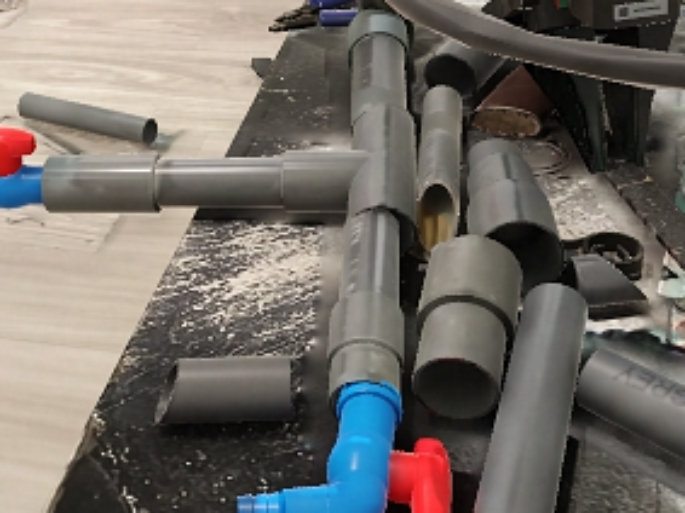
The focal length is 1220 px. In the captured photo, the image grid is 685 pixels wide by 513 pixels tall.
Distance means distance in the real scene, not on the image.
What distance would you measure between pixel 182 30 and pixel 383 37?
0.796 metres

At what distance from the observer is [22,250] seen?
1108 mm

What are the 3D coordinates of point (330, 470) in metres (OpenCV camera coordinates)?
(-0.005, 0.080, 0.473)

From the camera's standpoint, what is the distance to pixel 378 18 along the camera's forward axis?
0.771 m

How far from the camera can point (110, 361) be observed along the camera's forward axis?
974mm

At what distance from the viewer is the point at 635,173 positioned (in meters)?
0.665

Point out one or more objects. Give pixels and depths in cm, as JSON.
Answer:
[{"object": "large pipe assembly", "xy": [129, 182], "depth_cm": 64.5}, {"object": "long gray pipe", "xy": [666, 424], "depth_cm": 49.1}, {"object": "dark gray file", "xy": [664, 214], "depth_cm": 63.0}, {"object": "gray coupling", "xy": [463, 313], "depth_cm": 52.2}]

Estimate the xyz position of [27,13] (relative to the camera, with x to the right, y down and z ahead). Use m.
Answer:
(-0.420, -0.324, 1.577)

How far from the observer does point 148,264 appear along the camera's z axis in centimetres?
108.3

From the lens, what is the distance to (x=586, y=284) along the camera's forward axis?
56.9 cm

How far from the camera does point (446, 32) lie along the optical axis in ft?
0.625

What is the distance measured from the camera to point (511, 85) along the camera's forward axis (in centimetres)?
73.4
